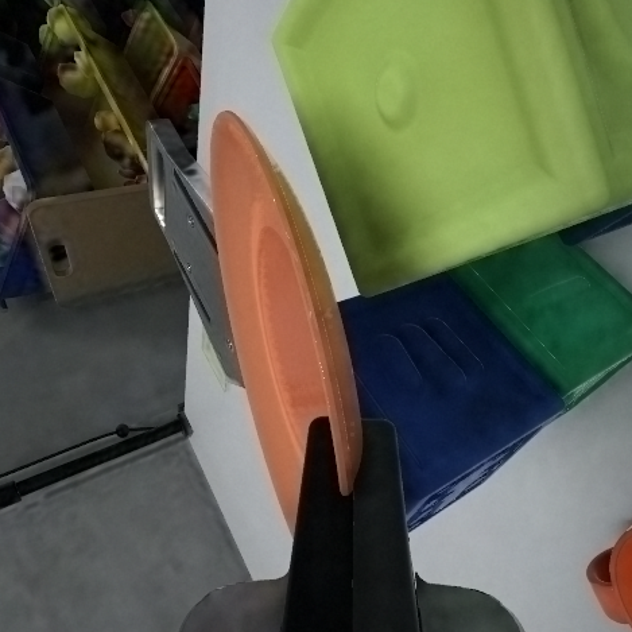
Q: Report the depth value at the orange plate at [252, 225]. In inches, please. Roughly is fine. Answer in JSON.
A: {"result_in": 5}
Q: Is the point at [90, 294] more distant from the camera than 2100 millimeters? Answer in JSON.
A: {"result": false}
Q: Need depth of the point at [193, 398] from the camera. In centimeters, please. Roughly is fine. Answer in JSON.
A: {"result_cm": 83}
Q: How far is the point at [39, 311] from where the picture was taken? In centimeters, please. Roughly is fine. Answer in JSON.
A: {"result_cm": 110}
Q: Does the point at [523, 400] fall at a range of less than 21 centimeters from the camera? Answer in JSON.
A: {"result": true}
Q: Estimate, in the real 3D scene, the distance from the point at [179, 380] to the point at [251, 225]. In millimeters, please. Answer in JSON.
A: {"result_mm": 1012}
